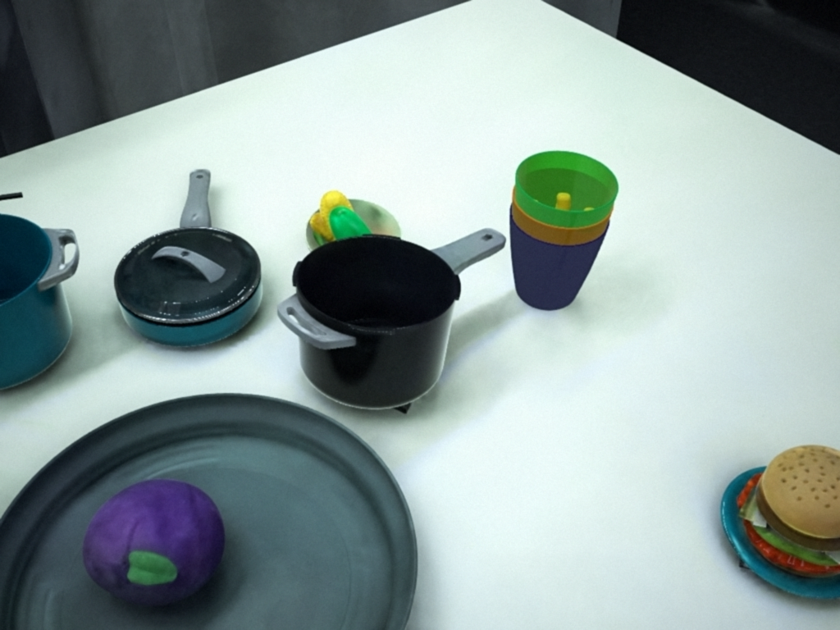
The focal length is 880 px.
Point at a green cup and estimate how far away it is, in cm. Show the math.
Location: (550, 171)
Endpoints: (515, 189), (618, 189)
Size in pixels = 618 - 515 = 103 px
Actual size: about 7.9 cm
Distance = focal length * actual size / size in pixels = 880 * 7.9 / 103 = 67.5 cm
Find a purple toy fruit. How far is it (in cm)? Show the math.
Location: (138, 554)
Endpoints: (96, 511), (215, 571)
Size in pixels = sqrt((215 - 96)^2 + (571 - 511)^2) = 133 px
Actual size: about 7.6 cm
Distance = focal length * actual size / size in pixels = 880 * 7.6 / 133 = 50.3 cm
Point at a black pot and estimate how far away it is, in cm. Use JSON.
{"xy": [392, 331], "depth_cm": 57.1}
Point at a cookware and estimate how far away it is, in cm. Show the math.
Location: (191, 267)
Endpoints: (114, 274), (260, 274)
Size in pixels = 260 - 114 = 146 px
Actual size: about 11.3 cm
Distance = focal length * actual size / size in pixels = 880 * 11.3 / 146 = 68.1 cm
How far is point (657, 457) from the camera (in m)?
0.623
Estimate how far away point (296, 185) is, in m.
0.838
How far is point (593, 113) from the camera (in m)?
0.953
